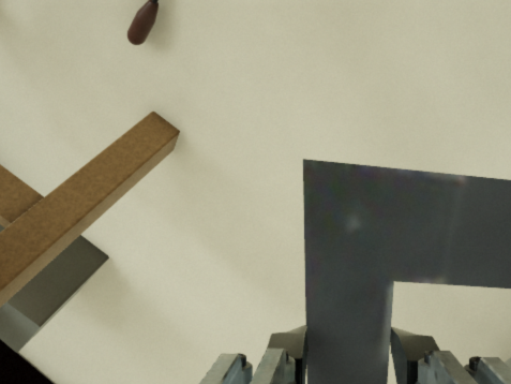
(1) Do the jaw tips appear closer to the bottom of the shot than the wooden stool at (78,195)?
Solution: Yes.
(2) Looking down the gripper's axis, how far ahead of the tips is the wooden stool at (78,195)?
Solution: 23.3cm.
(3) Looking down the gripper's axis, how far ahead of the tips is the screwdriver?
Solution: 22.4cm.
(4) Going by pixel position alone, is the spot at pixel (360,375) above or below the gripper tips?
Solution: Below.
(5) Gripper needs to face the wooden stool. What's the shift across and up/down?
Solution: Left: 22.8cm and up: 4.7cm.
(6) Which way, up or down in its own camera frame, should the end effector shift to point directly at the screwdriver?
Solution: Up.
